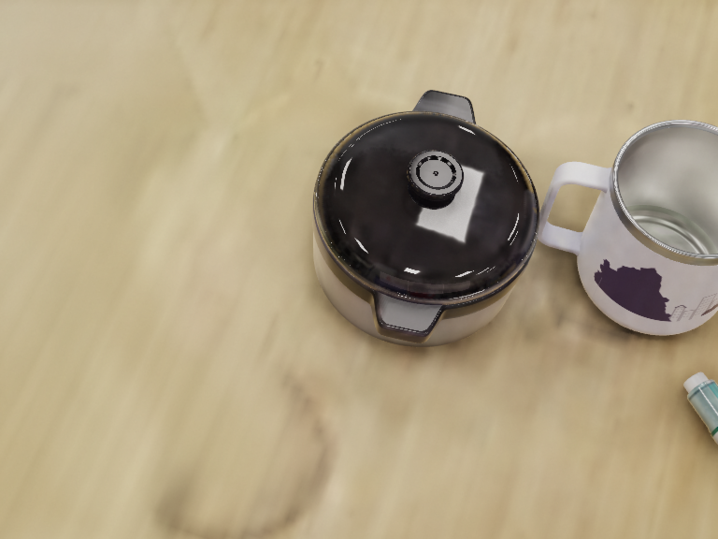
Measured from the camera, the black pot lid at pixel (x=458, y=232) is 30.4 inches away.
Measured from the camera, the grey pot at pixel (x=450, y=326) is 31.2 inches away.
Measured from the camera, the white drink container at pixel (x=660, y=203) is 34.0 inches away.
